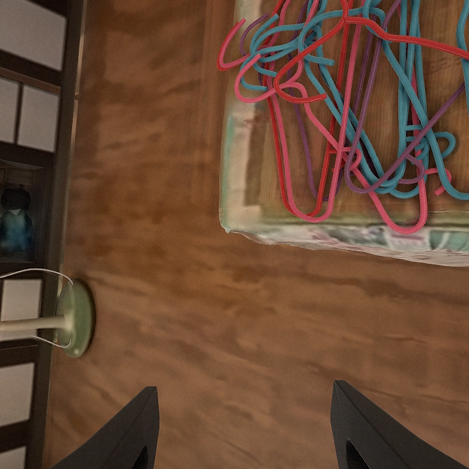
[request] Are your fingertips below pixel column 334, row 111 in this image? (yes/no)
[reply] Yes.
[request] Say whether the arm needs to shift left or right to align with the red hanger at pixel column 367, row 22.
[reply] Pretty sure it's right.
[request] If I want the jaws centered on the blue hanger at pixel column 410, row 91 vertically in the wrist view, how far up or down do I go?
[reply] Should be 87 millimeters up.
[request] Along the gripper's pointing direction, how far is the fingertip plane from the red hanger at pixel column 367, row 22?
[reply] I'd say 358 millimeters.
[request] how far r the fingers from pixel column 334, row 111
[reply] Looks like 405 millimeters.
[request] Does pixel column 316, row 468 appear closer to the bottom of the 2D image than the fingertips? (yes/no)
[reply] Yes.
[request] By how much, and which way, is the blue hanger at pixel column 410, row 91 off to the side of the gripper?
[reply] That's 176 millimeters to the right.
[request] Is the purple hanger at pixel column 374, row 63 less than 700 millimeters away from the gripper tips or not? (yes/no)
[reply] Yes.
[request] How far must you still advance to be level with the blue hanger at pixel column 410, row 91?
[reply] Around 333 millimeters forward.
